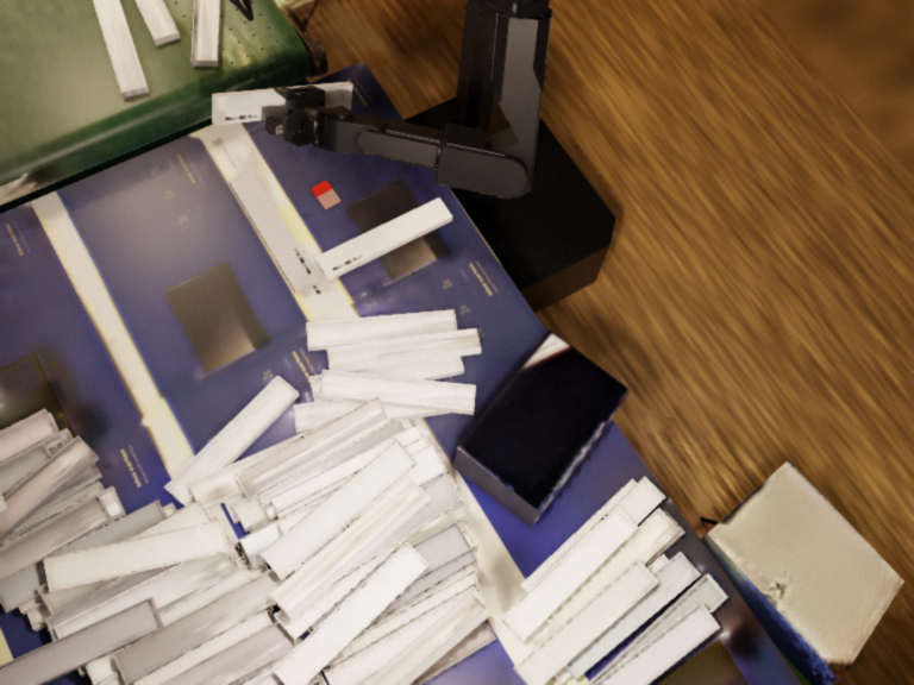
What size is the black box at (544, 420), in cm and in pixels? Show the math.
Actual span ≈ 31.8 cm
Edges: (489, 494), (590, 360)
Span in pixels = √((590 - 489)² + (494 - 360)²) = 168 px
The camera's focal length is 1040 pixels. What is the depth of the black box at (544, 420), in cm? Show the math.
Depth = focal length · actual span / span in pixels = 1040 · 31.8 / 168 = 196.9 cm
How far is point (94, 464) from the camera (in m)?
1.878
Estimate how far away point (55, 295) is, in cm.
207.2
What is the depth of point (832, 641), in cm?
205.3
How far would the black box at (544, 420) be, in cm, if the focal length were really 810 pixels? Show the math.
Depth = focal length · actual span / span in pixels = 810 · 31.8 / 168 = 153.3 cm
